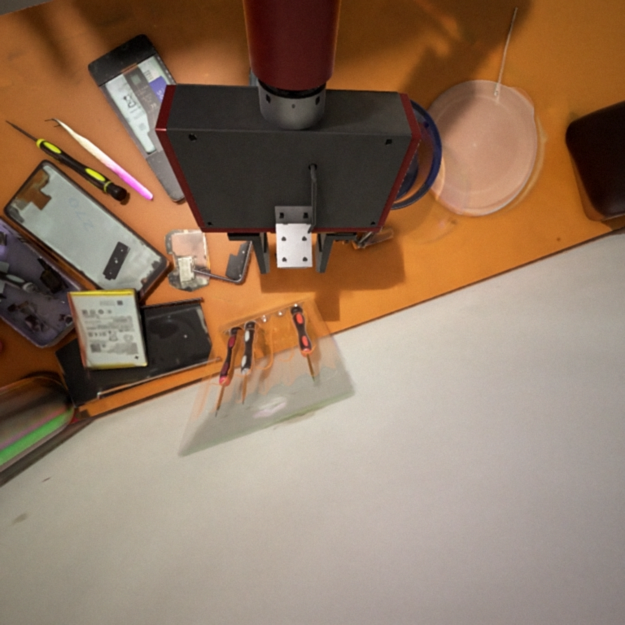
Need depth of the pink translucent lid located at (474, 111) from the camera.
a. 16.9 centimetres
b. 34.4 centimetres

b.

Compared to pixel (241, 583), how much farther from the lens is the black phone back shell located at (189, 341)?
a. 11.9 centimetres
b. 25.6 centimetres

b.

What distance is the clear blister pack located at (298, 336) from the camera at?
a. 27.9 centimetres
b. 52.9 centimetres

a.

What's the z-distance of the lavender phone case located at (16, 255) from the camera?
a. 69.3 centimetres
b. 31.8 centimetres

b.

